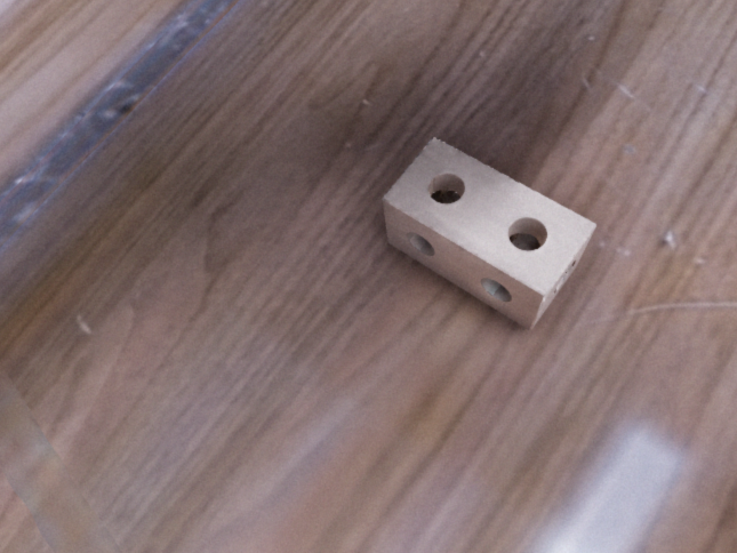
Input: If you measured straight from the wooden block @ x=482, y=251 to the surface at x=238, y=256 with a ruler, what would you get? [centimeters]
Output: 9.5
Input: Range to the surface at x=415, y=539? [centimeters]
Output: 17.7
Input: Could you estimate how far the wooden block @ x=482, y=251 is from the camera? [centimeters]
Output: 18.3
Input: What distance is there between the surface at x=49, y=376 and the surface at x=518, y=231? [centimeters]
Output: 17.3
